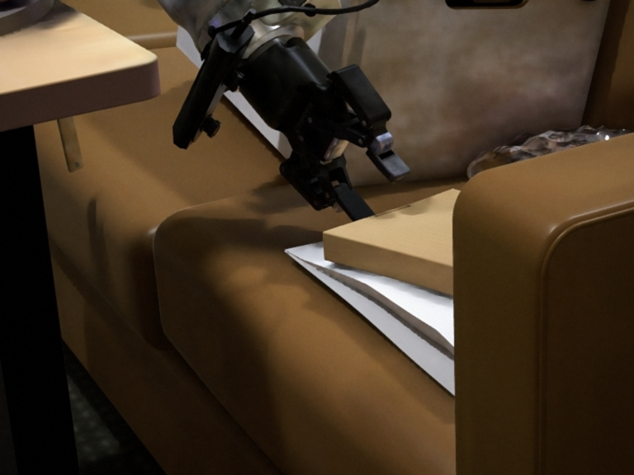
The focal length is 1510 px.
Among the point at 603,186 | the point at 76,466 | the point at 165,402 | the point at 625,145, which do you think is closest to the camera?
the point at 603,186

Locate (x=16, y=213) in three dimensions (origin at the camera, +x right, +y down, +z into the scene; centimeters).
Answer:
(-22.4, -1.8, 113.2)

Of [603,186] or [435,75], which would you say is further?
[435,75]

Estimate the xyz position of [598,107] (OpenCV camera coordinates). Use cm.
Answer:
(30.1, -13.9, 161.5)

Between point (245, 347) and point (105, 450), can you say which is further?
point (105, 450)

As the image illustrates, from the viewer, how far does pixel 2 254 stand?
1138 millimetres

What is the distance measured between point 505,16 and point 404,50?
117mm

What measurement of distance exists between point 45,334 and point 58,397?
0.06 meters

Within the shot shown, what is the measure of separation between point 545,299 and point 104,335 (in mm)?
1016

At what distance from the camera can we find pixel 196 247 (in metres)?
1.42

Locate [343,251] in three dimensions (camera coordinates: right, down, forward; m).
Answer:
(0.022, 0.012, 1.264)

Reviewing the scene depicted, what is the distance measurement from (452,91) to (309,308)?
1.188 feet

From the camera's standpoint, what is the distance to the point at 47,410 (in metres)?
1.20

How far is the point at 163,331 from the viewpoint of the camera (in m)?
1.56

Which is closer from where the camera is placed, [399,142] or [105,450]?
[399,142]

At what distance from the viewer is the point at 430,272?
3.912 feet

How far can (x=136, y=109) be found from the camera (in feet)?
5.95

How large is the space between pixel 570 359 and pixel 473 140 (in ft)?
2.40

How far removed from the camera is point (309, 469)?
1.23 meters

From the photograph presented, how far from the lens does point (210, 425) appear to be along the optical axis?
1.50 meters

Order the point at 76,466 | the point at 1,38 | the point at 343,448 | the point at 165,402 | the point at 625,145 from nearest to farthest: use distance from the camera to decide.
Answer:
the point at 625,145 → the point at 1,38 → the point at 343,448 → the point at 76,466 → the point at 165,402

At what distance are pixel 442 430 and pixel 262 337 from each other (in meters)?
0.23

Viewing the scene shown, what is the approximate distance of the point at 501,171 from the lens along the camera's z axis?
2.982 feet
